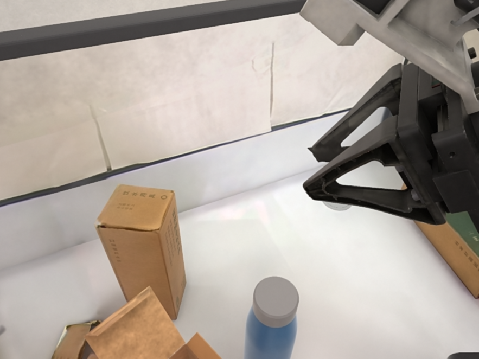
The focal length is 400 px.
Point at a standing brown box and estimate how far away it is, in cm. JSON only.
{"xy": [144, 237], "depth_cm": 43.1}
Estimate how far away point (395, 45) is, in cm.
17.4
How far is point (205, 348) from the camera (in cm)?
31.4
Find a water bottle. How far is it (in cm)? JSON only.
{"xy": [281, 321], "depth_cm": 37.0}
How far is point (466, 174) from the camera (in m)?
0.170
